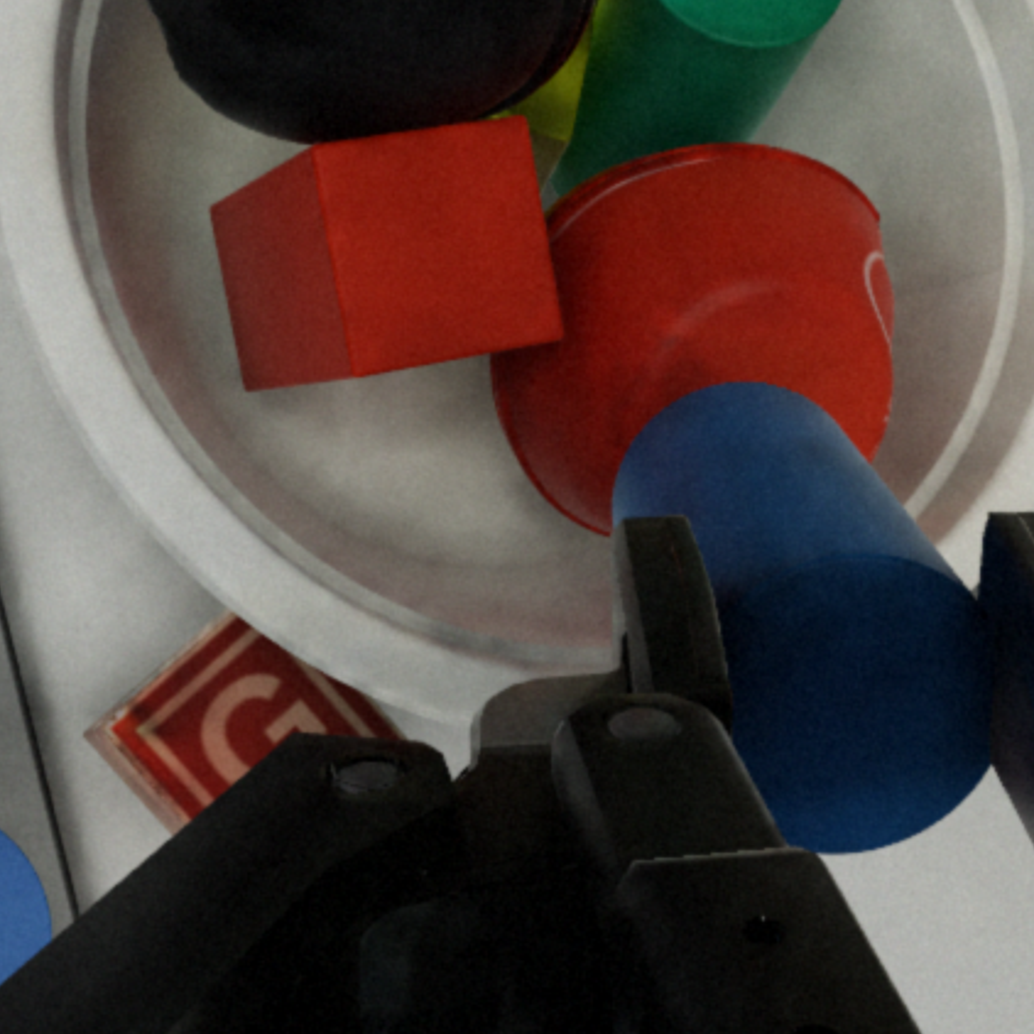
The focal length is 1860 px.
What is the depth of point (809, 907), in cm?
9.7
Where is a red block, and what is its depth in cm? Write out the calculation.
Position in the image: (334, 290)
Opposite edges: (363, 137), (404, 369)
Size in pixels = sqrt((404 - 363)^2 + (369 - 137)^2) = 236 px
Actual size ≈ 2.8 cm
Distance from the camera = focal length * actual size / size in pixels = 1860 * 2.8 / 236 = 22.1 cm
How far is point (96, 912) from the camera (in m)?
0.105
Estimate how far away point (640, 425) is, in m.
0.239
